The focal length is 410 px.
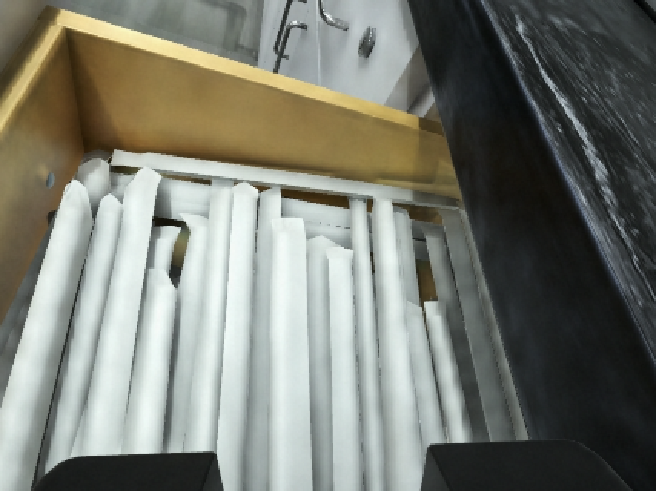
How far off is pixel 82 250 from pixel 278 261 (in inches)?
3.44

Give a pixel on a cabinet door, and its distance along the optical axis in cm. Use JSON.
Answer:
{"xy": [306, 48], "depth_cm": 57.8}

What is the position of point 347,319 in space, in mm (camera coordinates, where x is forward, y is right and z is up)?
(213, 10, -39)

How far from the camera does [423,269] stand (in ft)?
0.960

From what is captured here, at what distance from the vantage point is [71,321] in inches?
6.53

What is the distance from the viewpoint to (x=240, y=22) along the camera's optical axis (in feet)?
5.382

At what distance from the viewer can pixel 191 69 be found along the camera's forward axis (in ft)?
0.651

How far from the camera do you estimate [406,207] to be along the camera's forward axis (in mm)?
297

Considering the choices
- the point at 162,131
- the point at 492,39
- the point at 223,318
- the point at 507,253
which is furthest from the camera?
the point at 162,131

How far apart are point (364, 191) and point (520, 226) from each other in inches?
5.54

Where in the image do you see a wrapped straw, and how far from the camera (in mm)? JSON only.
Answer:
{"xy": [283, 450], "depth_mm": 159}

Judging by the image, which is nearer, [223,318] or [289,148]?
[223,318]

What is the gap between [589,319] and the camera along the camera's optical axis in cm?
10.6

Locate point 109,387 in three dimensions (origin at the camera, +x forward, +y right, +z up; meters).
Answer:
(0.155, -0.085, -0.056)

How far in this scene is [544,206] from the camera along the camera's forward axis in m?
0.125

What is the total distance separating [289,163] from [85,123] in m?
0.118

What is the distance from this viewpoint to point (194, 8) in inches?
62.10

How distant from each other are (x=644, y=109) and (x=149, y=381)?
9.07 inches

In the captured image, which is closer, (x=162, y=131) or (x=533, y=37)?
(x=533, y=37)
